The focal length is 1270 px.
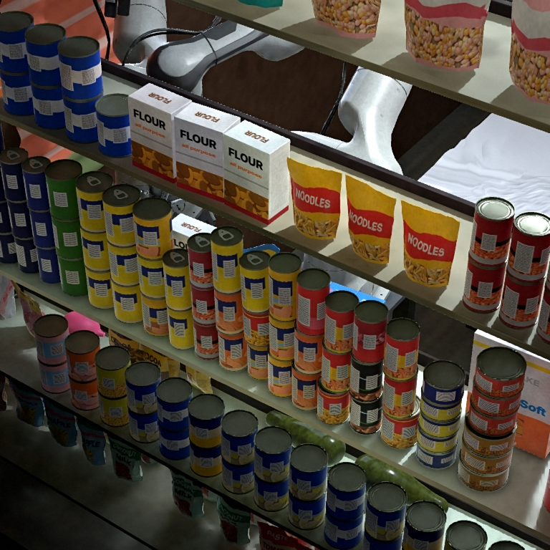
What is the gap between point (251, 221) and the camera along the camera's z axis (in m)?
1.953

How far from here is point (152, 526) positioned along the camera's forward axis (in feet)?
8.863

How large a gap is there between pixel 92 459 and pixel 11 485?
1.516 feet

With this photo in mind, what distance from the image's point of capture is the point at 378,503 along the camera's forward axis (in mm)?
2166

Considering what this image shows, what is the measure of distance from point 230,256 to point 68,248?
401 millimetres

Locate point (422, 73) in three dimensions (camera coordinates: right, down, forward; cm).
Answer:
(18.8, -25.8, 162.8)

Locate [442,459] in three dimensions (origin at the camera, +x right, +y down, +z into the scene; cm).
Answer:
(26.5, 29.2, 201.7)

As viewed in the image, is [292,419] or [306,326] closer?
[306,326]

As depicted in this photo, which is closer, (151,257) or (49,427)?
(151,257)

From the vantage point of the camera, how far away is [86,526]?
3.080m

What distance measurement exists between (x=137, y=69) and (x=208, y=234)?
45.9cm

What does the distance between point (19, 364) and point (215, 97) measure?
1.112 m

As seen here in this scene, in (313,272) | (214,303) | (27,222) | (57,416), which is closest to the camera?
(313,272)

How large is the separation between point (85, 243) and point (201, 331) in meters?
0.269

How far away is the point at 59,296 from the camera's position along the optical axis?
93.76 inches

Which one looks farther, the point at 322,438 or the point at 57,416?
the point at 57,416

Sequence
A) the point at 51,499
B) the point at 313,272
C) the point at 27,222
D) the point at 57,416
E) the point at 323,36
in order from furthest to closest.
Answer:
the point at 51,499, the point at 57,416, the point at 27,222, the point at 313,272, the point at 323,36

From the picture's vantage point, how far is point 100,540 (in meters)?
3.048

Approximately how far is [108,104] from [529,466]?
89.2cm

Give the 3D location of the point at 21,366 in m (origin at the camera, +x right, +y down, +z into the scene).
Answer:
(-0.529, 0.191, 2.661)

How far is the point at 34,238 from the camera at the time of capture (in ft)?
7.710

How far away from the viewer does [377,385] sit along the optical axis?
2014mm

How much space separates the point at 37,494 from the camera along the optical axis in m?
3.157
